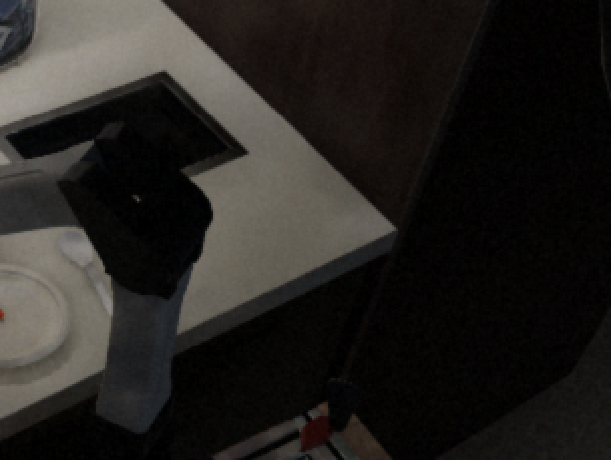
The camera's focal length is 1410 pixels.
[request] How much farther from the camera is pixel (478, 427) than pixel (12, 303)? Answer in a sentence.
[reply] I'd say 1.16 metres.
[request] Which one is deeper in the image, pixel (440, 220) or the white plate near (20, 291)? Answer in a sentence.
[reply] It's pixel (440, 220).
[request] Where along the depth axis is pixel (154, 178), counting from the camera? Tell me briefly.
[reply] About 1.20 metres.
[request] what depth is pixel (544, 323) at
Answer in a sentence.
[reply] It's about 2.58 metres away.
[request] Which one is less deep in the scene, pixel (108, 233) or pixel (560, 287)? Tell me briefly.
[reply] Closer: pixel (108, 233)
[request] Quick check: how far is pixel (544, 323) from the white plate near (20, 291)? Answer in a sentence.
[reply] That's roughly 1.24 metres.
